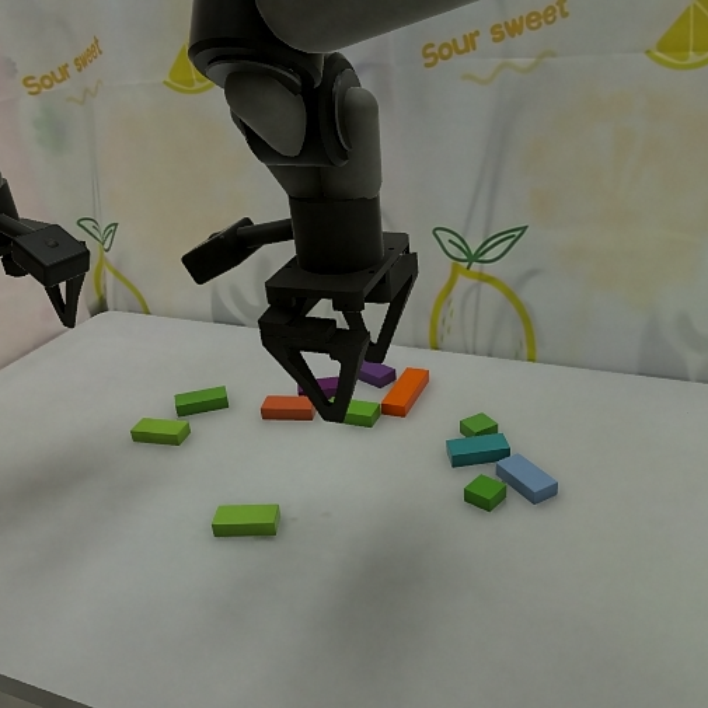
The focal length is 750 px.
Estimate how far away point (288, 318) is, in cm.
46.1
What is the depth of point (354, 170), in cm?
42.7
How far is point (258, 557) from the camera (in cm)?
63.6
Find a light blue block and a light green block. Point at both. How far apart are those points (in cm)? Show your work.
Light blue block: pixel (536, 487), depth ≈ 67.2 cm
Light green block: pixel (237, 516), depth ≈ 66.1 cm
Offset in the image plane ≈ 26.7 cm
Depth offset = 67.2 − 66.1 = 1.1 cm
Distance = √(offset in the image plane² + depth offset²) = √(26.7² + 1.1²) = 26.7 cm
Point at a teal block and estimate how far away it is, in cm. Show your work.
Pixel: (457, 456)
Edges: (447, 454), (510, 445)
Apparent size = √((510 − 447)² + (454 − 445)²) = 64 px
Actual size ≈ 6.2 cm
Depth = focal length × actual size ÷ apparent size = 750 × 6.2 ÷ 64 = 72.7 cm
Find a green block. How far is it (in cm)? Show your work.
Pixel: (218, 396)
Edges: (175, 406), (226, 396)
Apparent size = √((226 − 175)² + (406 − 396)²) = 52 px
Actual size ≈ 5.7 cm
Depth = focal length × actual size ÷ apparent size = 750 × 5.7 ÷ 52 = 82.2 cm
